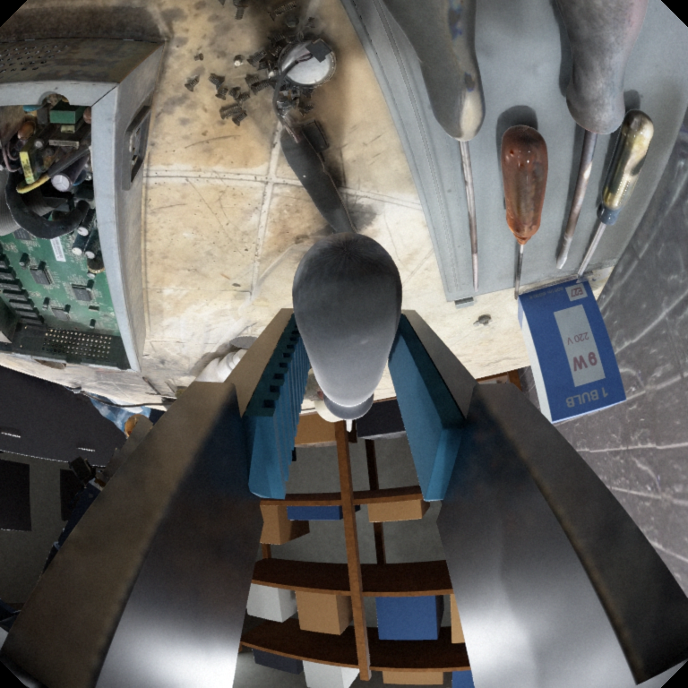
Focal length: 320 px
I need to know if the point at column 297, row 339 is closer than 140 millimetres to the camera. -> yep
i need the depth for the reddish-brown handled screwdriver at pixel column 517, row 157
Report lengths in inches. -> 4 inches
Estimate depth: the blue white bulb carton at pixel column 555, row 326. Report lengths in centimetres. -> 25 centimetres
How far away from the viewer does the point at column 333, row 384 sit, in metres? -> 0.09 metres
